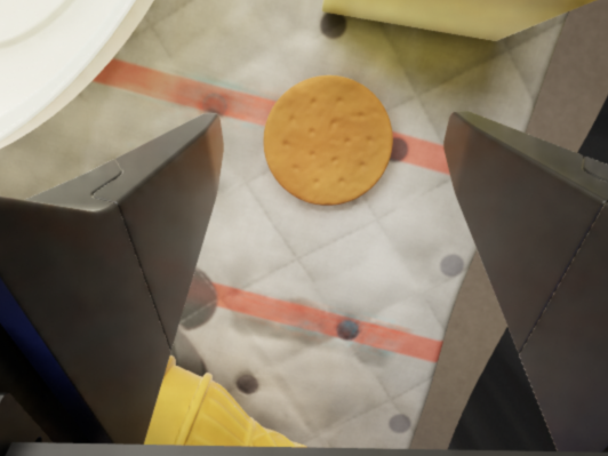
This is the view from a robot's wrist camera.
Prompt: What lateral offset do the fingertips have to make up to be aligned with the spot at pixel (397, 124), in cm? Reply in plain English.
Response: My estimate is 2.4 centimetres to the right.

Prompt: What forward advance puts the fingertips level with the flat round brown cookie, in cm? Reply in plain English.
Response: Approx. 2.2 centimetres.

Prompt: If the hand keeps moving straight where it points, how far until the fingertips are level with the spot at pixel (449, 285), in cm? Reply in plain English.
Response: 0.5 centimetres or so.

Prompt: Compared with the jaws, is the spot at pixel (449, 285) on the left or the right? Reply in plain English.
Response: From what I can see, right.

Prompt: Is the gripper going to be short of the spot at pixel (397, 124) even after moving 4.7 centimetres in the direction it points?
Response: No.

